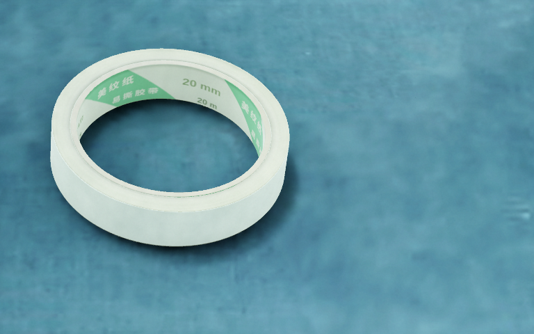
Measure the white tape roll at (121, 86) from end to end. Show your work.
Real size ≈ 9.6 cm
Edge pixels: (50, 147), (288, 147)
Size in the image = 288 − 50 = 238 px
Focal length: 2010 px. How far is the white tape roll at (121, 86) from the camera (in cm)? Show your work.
Depth = focal length × real size / size in the image = 2010 × 9.6 / 238 = 81.1 cm
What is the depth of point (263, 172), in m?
0.808
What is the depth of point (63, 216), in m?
0.807
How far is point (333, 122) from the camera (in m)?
0.863
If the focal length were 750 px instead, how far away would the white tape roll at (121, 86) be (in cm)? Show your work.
Depth = focal length × real size / size in the image = 750 × 9.6 / 238 = 30.3 cm
